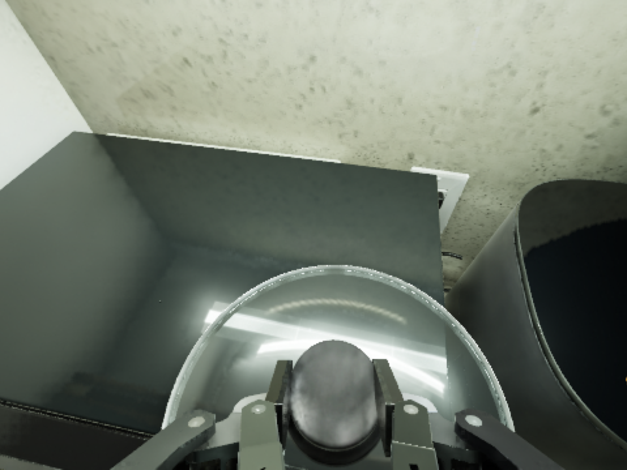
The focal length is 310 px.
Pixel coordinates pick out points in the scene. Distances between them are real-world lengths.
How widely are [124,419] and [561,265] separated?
0.347m

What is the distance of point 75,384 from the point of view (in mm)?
223

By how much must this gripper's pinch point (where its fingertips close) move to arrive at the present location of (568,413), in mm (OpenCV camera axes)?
(163, 51, 47)

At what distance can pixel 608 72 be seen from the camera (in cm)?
25.9

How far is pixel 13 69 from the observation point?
1.234 ft

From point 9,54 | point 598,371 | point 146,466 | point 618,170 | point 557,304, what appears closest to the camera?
point 146,466

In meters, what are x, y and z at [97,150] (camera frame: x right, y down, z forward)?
(-0.268, -0.105, 0.398)

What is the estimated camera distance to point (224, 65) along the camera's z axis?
349 millimetres

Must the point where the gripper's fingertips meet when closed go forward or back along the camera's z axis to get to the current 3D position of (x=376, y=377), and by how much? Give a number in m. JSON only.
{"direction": "back", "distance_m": 0.019}

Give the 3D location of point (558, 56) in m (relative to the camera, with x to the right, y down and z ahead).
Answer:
(0.218, -0.158, 0.260)

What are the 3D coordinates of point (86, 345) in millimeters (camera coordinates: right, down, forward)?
(-169, 83, 240)

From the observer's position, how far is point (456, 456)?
0.093 m

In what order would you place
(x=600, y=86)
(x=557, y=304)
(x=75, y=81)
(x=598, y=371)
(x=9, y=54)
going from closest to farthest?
(x=598, y=371) < (x=557, y=304) < (x=600, y=86) < (x=9, y=54) < (x=75, y=81)

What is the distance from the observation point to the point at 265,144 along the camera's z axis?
0.419 m

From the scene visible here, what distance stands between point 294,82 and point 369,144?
4.41 inches

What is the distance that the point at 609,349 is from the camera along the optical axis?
20.6 centimetres

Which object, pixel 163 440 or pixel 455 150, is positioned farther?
pixel 455 150

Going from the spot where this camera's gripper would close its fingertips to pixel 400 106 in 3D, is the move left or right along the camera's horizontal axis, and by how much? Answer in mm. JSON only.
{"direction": "right", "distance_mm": 87}

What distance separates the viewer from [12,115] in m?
0.383

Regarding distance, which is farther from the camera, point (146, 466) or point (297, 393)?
point (297, 393)

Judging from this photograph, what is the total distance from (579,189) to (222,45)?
39.9 cm

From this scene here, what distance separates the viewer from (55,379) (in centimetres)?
22.5

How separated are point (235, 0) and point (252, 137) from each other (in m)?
0.152

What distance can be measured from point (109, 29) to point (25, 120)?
16.2 centimetres

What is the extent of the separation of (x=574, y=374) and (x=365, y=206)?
21.3 cm

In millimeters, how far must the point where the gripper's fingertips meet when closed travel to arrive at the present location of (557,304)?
194
